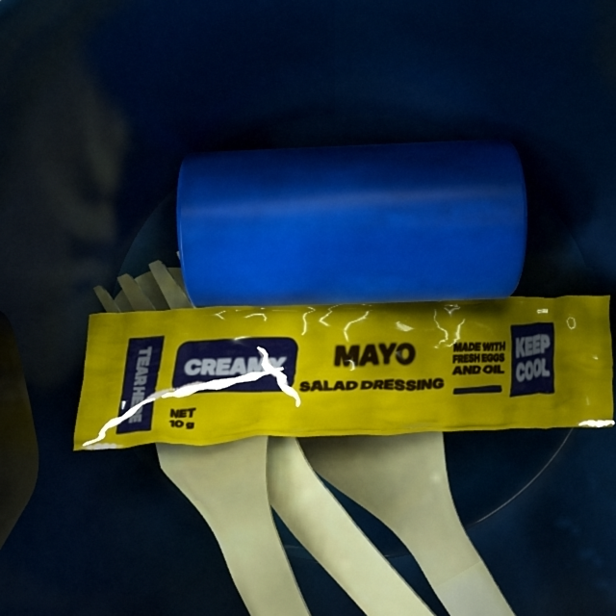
### Is the tool tip left of the yellow sachet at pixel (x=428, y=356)?
yes

### What is the depth gap between the gripper fingertips and the yellow sachet, along the approach direction only? A rough figure will do.
2 inches more.

### After going 3 inches forward, am I still short of the blue cylinder?
no

### aligned with the spot at pixel (x=500, y=179) within 0.6 inches?
no

### In gripper-forward terms, how far away is the spot at pixel (x=505, y=321) from the tips? A rough figure will do.
About 2 inches along the axis.

